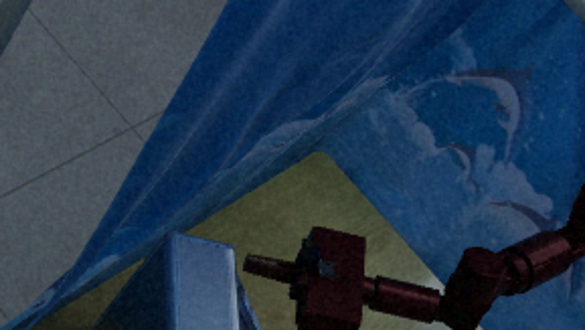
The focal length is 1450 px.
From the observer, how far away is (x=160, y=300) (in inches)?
72.35

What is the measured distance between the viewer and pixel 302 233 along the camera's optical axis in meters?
2.389

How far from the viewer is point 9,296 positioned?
115.82 inches

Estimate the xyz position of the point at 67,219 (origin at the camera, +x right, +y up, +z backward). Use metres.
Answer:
(-0.482, -0.118, -3.130)

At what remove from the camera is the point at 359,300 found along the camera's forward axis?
6.062ft

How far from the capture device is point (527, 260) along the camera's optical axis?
1.945 m

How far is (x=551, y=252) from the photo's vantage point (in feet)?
6.471

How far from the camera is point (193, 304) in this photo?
1.821 meters

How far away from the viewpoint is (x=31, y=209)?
3098 mm

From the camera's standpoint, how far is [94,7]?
354.9cm

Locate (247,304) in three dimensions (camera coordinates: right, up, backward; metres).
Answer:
(-0.058, -0.181, -1.883)

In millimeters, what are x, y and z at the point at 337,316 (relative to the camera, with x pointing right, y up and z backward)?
(56, -191, -1821)
